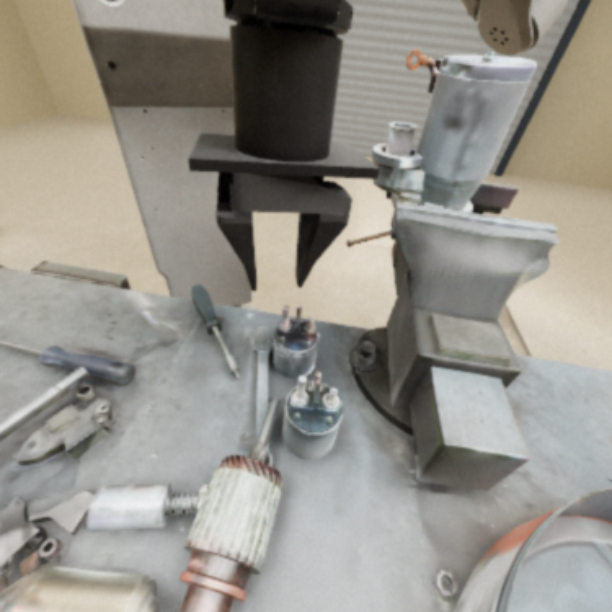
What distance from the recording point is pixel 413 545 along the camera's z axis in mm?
241

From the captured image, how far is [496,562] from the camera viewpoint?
208 mm

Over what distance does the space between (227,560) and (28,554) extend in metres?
0.146

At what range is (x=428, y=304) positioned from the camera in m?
0.292

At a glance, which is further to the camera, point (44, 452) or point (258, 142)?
point (44, 452)

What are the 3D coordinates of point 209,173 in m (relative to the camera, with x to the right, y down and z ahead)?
(-0.151, -0.210, 0.481)

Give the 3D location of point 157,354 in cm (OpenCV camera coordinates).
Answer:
(-16.8, 5.5, 34.9)

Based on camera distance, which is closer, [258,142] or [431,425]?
[258,142]

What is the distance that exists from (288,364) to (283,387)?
0.093ft

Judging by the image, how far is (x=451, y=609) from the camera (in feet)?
0.711

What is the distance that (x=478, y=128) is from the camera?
258mm

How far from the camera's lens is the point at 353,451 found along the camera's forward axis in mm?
290

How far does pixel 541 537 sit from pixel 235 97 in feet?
1.250

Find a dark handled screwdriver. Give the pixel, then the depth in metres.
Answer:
(199, 302), 0.388 metres

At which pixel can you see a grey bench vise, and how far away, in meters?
[438, 314], 0.288 meters

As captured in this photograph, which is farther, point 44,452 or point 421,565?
point 44,452

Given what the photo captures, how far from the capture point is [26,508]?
237 millimetres

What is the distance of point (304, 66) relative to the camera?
0.458 ft

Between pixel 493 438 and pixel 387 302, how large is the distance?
1764 mm
